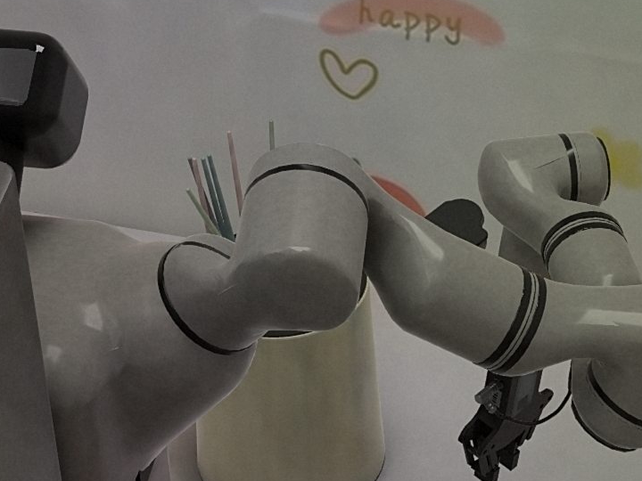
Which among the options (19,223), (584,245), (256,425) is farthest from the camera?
(256,425)

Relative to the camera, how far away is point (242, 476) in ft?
7.663

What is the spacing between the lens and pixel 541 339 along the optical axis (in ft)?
5.926

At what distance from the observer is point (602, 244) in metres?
1.919

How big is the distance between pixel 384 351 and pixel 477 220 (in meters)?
0.392

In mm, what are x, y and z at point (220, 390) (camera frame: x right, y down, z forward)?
(-66, 99, 1848)

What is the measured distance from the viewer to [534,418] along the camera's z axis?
222.4cm

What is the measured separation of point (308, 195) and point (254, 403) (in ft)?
1.817

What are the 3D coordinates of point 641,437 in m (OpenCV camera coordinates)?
(0.211, 0.130, 1.853)

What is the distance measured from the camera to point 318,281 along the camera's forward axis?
1.730m

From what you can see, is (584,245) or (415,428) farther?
(415,428)

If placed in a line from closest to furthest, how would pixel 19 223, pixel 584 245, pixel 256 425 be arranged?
pixel 19 223, pixel 584 245, pixel 256 425

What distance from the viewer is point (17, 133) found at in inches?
71.87

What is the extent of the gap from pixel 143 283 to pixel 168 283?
0.020 meters

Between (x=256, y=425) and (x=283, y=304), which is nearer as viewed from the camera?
(x=283, y=304)

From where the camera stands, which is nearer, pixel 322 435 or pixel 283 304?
pixel 283 304

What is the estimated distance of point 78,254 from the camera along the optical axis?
1865mm

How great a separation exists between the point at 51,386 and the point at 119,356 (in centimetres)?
5.5

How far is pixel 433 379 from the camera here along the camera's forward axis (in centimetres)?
248.1

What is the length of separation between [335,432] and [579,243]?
0.448 meters

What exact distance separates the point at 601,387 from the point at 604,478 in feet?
1.772

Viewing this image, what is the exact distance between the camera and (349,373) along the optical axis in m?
2.288

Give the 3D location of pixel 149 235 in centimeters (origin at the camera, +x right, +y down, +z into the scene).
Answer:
(-16.2, -0.5, 265.9)
